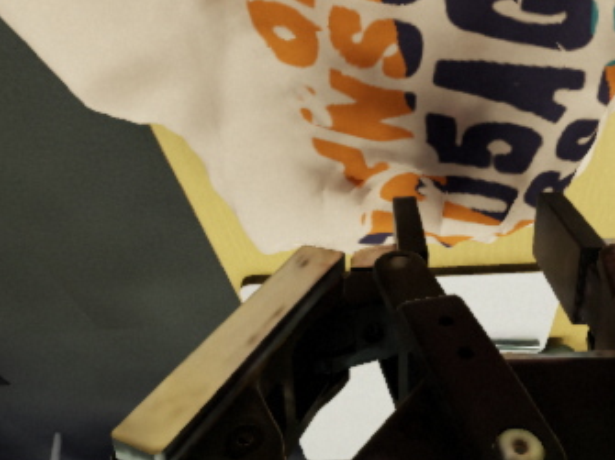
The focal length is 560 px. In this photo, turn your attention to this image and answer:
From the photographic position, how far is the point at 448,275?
32.5cm

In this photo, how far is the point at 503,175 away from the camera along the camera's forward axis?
164 mm

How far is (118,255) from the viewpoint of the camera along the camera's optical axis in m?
1.580

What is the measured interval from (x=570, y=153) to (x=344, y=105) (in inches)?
2.81

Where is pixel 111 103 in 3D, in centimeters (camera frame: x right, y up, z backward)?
(-7.7, 5.2, -23.1)

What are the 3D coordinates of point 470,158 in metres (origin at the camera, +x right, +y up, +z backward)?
(0.052, 0.023, -0.167)

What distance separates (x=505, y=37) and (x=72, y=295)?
177.1 cm

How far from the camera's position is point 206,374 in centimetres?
9.0

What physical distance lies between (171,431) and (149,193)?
4.444 feet

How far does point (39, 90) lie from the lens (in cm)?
117.4

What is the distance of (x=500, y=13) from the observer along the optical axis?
0.496 feet

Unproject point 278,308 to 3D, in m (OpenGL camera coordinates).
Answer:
(-0.005, -0.014, -0.104)

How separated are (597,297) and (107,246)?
1.546 metres

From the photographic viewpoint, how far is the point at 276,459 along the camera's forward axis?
0.079 meters

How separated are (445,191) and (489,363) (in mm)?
97

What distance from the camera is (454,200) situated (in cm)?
17.2

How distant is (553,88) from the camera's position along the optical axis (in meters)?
0.151
